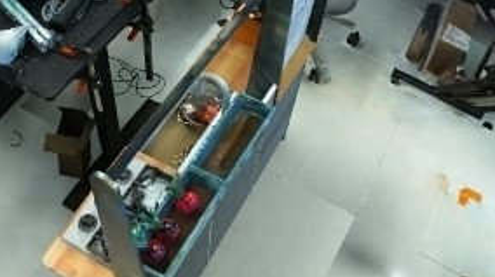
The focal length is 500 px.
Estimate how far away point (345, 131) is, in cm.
216.8
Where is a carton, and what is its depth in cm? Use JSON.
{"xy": [79, 121], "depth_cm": 189.4}
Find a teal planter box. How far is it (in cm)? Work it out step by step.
Position in the image: (230, 150)
Endpoints: (210, 130), (248, 156)
Span in pixels = √((248 - 210)² + (156 - 130)²) = 46 px
Actual span ≈ 11.1 cm
Depth = focal length × actual span / span in pixels = 500 × 11.1 / 46 = 120.7 cm
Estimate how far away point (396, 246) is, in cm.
190.0
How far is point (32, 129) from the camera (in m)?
2.068
